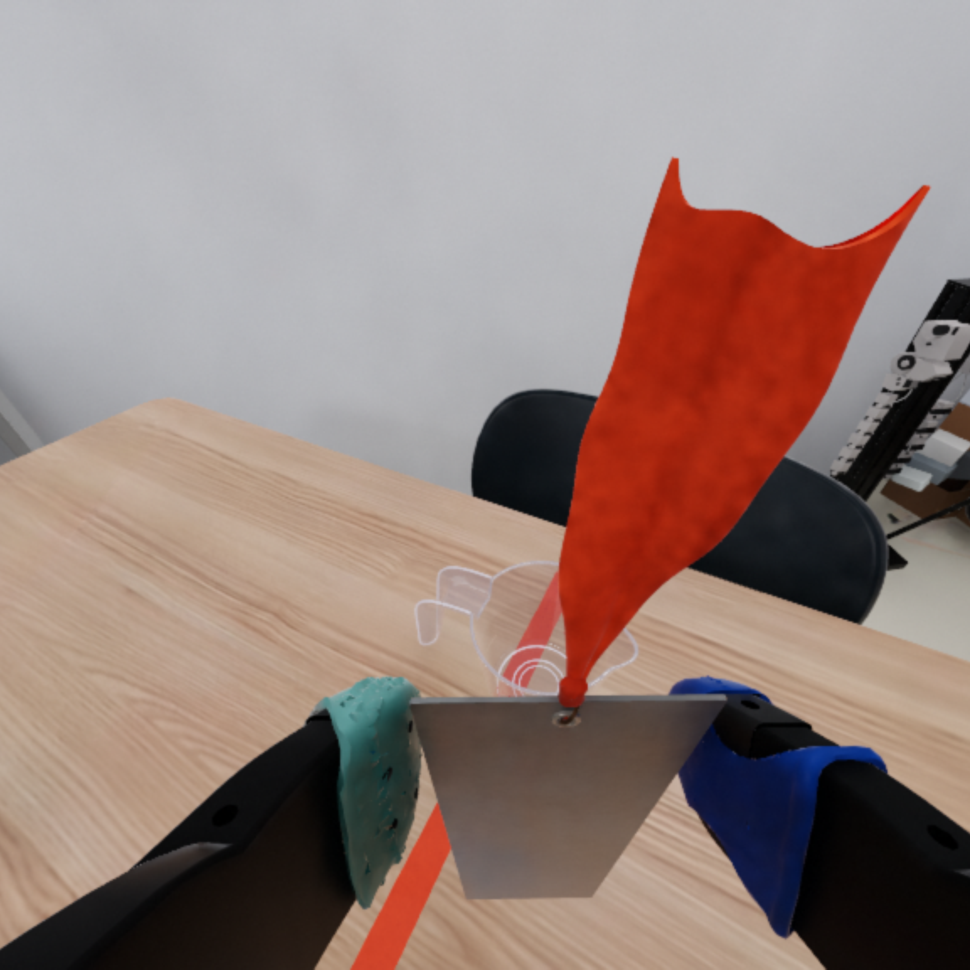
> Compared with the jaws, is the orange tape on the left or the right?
left
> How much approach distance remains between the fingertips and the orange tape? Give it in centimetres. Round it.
roughly 8cm
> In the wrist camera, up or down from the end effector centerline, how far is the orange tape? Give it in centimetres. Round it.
23cm down
